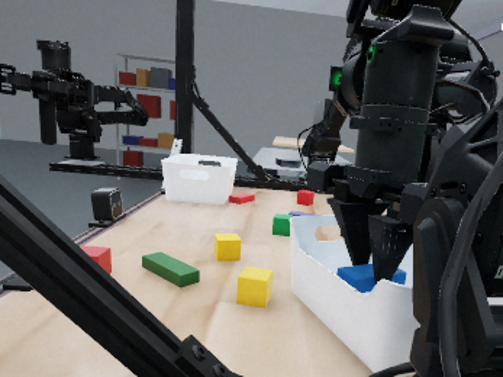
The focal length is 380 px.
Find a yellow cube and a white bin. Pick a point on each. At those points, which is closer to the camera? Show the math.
Yellow cube: at (255, 287), depth ~ 37.3 cm
White bin: at (181, 181), depth ~ 76.4 cm
Compare the depths: 37.3 < 76.4
Closer: yellow cube
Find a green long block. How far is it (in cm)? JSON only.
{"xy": [168, 266], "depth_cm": 41.9}
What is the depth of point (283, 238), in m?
0.612
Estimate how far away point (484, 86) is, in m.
0.530
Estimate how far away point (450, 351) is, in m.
0.119
